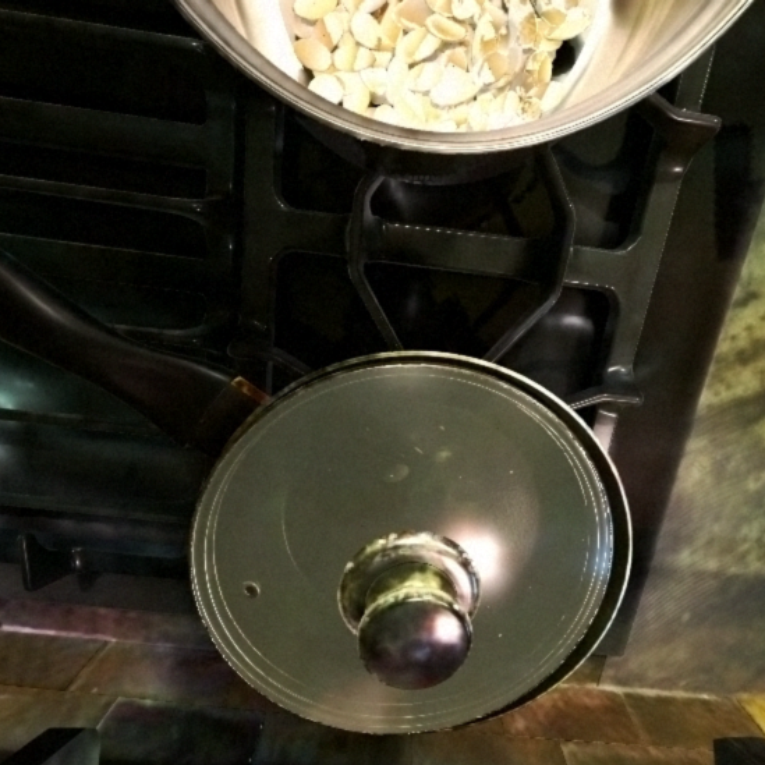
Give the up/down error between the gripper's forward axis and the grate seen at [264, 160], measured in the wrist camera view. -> Up: 19.9 centimeters.
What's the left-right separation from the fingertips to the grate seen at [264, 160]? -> Left: 7.4 centimeters.
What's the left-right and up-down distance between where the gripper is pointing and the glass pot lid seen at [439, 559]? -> Right: 1.3 centimeters / up: 0.8 centimeters.
